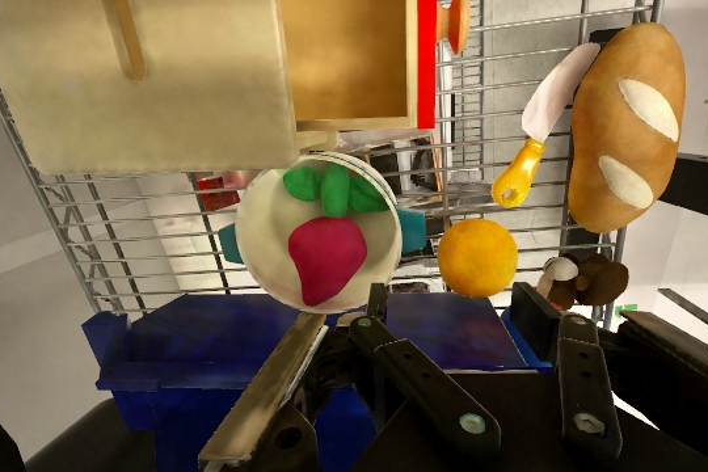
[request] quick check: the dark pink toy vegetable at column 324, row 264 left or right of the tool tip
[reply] Left
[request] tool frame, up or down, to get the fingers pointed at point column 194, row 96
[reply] Up
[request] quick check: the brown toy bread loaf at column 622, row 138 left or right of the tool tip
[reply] Right
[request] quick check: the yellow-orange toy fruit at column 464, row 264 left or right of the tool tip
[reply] Right
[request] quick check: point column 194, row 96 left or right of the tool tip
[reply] Left
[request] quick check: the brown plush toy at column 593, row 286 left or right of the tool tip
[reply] Right
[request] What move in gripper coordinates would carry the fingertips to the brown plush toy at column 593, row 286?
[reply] Right: 13.4 cm; down: 3.1 cm; forward: 7.9 cm
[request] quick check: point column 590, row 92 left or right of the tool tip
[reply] Right
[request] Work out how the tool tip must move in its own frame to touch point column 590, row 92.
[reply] Right: 10.5 cm; up: 11.2 cm; forward: 7.4 cm
